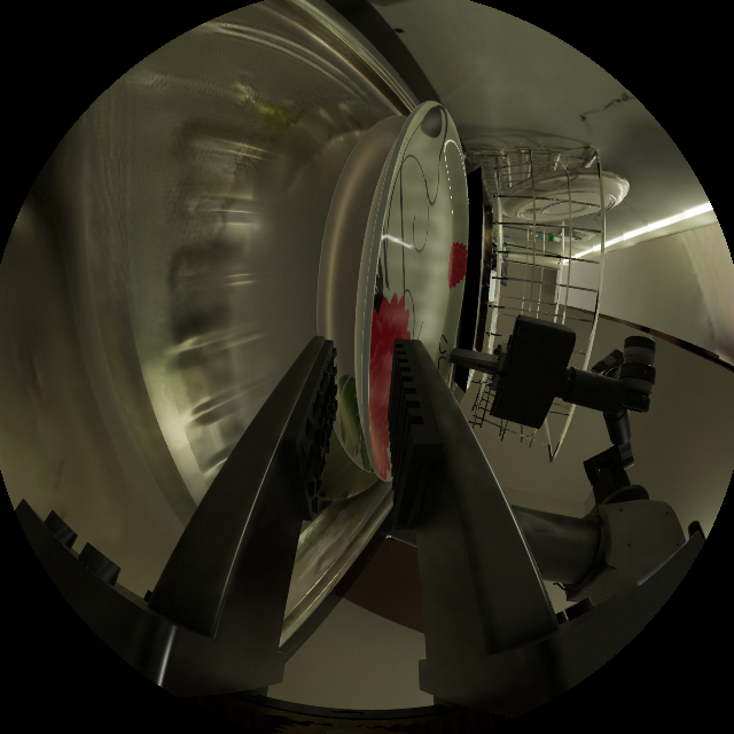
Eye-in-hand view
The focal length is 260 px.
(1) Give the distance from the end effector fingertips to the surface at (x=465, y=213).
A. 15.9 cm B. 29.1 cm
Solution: B
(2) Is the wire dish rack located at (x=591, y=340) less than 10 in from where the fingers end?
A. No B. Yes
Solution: A
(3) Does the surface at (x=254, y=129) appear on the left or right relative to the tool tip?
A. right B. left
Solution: B
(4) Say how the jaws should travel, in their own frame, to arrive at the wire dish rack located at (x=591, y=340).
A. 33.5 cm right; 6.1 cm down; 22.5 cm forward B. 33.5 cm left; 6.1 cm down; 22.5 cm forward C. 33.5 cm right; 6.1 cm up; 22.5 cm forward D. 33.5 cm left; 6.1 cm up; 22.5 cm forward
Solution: A
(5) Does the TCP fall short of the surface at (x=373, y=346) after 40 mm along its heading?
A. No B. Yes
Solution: B
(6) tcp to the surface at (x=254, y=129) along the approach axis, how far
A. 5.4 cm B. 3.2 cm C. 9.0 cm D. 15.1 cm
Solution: B
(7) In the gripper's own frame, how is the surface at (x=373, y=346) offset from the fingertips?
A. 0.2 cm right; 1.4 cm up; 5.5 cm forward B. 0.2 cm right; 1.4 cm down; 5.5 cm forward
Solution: B
